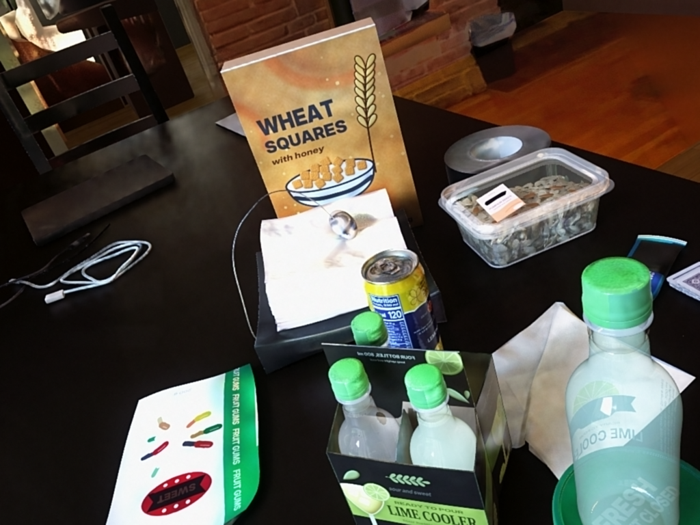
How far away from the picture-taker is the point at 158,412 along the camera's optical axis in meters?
0.68

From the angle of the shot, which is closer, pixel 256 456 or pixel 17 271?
pixel 256 456

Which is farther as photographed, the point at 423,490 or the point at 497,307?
the point at 497,307

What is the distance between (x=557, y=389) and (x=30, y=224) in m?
1.12

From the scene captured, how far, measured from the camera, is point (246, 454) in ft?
1.98

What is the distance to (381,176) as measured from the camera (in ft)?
2.77

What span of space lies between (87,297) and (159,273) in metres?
0.12

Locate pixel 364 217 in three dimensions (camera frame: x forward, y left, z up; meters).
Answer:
(0.783, -0.018, 0.056)

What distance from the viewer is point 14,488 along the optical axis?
666 millimetres

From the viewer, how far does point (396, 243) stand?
714 millimetres

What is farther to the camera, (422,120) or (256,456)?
(422,120)

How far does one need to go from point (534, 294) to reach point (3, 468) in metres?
0.63

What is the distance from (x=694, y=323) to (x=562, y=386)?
15.3cm

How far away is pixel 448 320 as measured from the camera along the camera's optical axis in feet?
2.31

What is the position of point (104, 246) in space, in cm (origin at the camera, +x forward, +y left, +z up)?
(113.0, 44.6, 2.9)

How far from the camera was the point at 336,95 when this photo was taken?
78.1cm

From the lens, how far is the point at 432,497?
1.422ft

